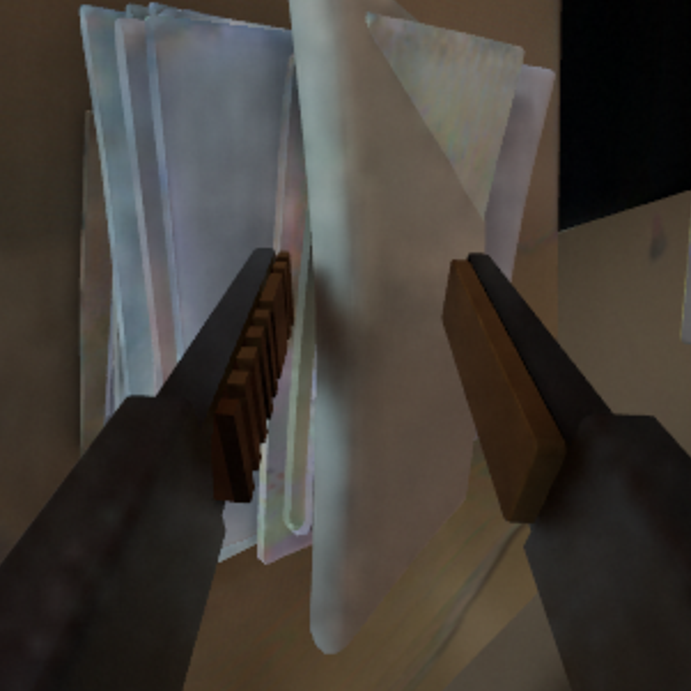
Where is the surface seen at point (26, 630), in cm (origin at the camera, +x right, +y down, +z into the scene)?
(-1.8, 1.4, 2.5)

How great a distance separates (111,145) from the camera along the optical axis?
9.2 cm

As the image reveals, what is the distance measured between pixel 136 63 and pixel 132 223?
0.049 metres

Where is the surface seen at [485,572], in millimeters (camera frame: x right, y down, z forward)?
(121, 179, 398)

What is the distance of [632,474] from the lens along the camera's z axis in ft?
0.108

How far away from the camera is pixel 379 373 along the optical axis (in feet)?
0.293

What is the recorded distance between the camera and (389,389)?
9.4 centimetres

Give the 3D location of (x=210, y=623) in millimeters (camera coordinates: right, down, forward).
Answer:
(-76, 138, 251)

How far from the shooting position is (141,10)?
0.246 feet

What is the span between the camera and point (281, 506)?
0.125m

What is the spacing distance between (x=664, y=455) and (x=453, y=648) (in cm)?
44.2

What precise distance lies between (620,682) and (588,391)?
0.075 feet

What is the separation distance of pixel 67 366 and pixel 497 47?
195mm

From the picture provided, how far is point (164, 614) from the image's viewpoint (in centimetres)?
3.7

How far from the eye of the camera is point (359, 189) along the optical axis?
0.072 m

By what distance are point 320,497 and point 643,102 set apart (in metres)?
0.725

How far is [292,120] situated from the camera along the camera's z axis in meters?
0.079
